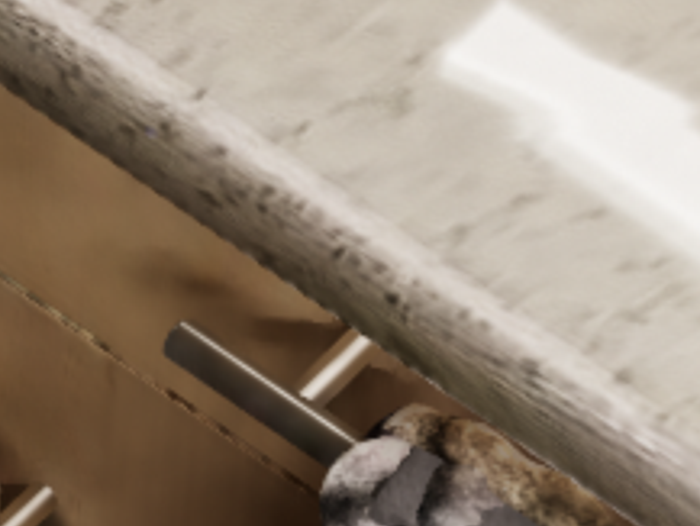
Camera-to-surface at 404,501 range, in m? 1.91 meters.
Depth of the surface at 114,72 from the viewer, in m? 1.90 meters.
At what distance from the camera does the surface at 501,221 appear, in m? 1.88 meters.
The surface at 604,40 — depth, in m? 1.91 meters.
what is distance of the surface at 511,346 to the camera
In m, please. 1.86 meters.
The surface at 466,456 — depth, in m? 1.92 meters.
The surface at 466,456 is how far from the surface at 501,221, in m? 0.07 meters.
